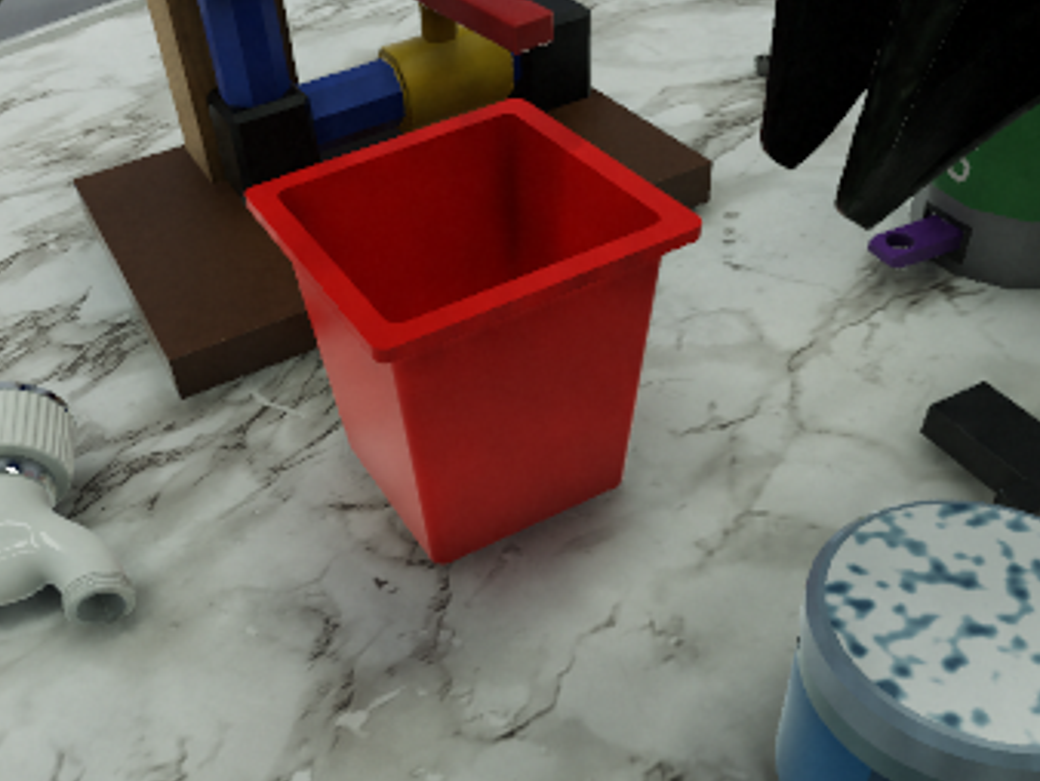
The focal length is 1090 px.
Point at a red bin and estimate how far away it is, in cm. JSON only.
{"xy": [521, 272], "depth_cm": 34.7}
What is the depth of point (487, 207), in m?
0.34
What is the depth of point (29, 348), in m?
0.42
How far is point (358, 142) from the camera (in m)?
0.47
